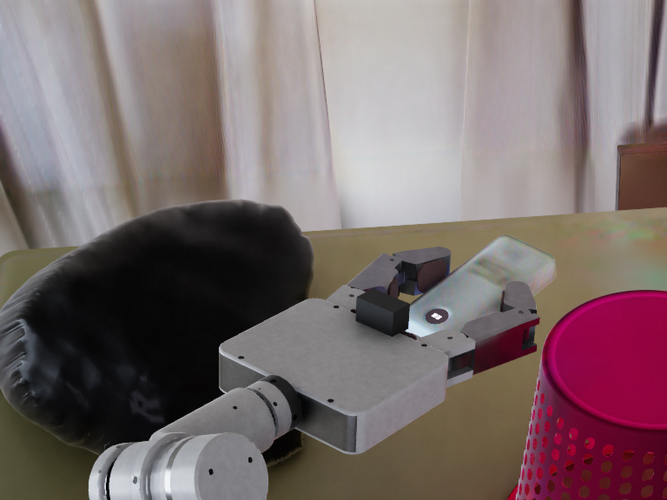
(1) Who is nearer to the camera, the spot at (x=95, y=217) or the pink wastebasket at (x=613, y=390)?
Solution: pink wastebasket at (x=613, y=390)
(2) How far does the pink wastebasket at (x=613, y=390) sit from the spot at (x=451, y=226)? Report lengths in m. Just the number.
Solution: 0.65
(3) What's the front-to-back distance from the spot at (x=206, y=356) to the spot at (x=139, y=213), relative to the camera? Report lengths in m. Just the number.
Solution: 1.31
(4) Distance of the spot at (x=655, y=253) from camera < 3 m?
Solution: Yes
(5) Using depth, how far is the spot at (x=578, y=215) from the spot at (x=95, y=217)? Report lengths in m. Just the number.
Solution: 1.19
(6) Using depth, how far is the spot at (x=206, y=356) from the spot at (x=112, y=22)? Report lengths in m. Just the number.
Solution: 1.27
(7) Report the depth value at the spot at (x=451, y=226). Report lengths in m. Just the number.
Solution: 2.04
